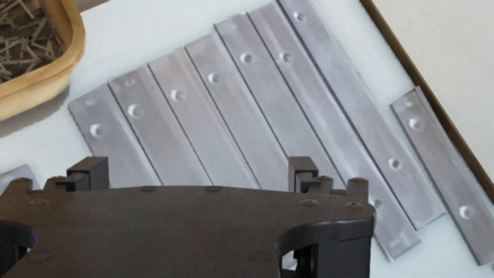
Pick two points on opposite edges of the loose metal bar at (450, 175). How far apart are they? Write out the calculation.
True size ≈ 3.1 cm
Edge pixels: (433, 185), (465, 167)
Size in pixels = √((465 - 433)² + (185 - 167)²) = 37 px
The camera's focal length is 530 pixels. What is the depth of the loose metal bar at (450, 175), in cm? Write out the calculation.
Depth = focal length · true size / size in pixels = 530 · 3.1 / 37 = 44.4 cm
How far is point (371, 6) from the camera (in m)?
0.451
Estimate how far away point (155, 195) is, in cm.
12.4
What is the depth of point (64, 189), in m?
0.147
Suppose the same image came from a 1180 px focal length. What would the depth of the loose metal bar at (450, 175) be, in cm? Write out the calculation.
Depth = focal length · true size / size in pixels = 1180 · 3.1 / 37 = 98.9 cm
